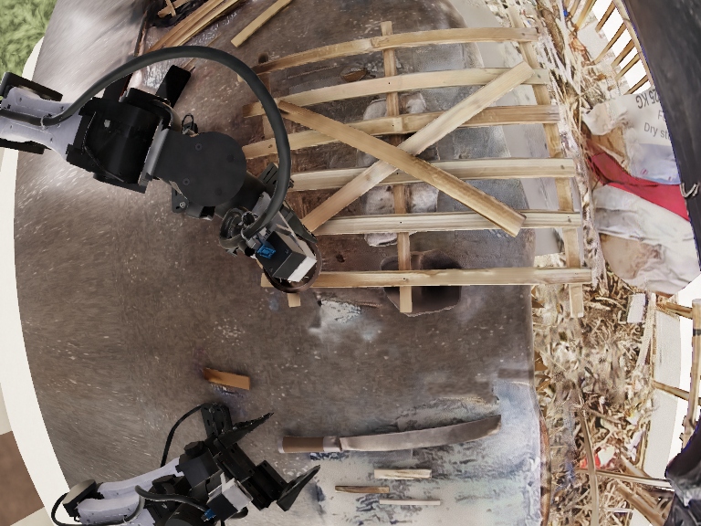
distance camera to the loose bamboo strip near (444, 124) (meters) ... 0.45
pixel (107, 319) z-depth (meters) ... 0.75
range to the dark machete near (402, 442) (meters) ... 0.57
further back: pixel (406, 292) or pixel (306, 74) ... pixel (306, 74)
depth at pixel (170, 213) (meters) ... 0.69
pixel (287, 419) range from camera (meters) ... 0.63
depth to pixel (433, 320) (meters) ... 0.57
